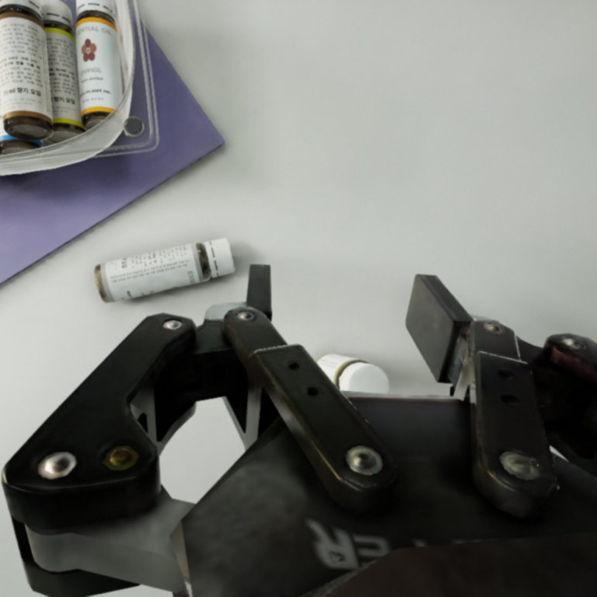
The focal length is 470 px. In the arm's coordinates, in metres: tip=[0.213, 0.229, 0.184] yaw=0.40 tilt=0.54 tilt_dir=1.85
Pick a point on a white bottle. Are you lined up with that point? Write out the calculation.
White bottle: at (30, 50)
Where the gripper would land: (287, 306)
Gap right in the picture ≈ -0.149 m
Gap up in the picture ≈ 0.124 m
Picture right, in the arm's axes = (cos(yaw), sin(yaw)) = (cos(0.40), sin(0.40)) = (0.921, 0.389)
Picture up, in the arm's axes = (-sin(yaw), cos(yaw)) = (-0.389, 0.921)
Move = gap right · picture right + gap up · picture up = -0.149 · (0.921, 0.389) + 0.124 · (-0.389, 0.921) = (-0.185, 0.056) m
New position = tip + move = (0.213, 0.229) + (-0.185, 0.056) = (0.028, 0.285) m
Length of the move = √((-0.185)² + 0.056²) = 0.193 m
Lined up (within 0.02 m)? 0.193 ≥ 0.02, so no
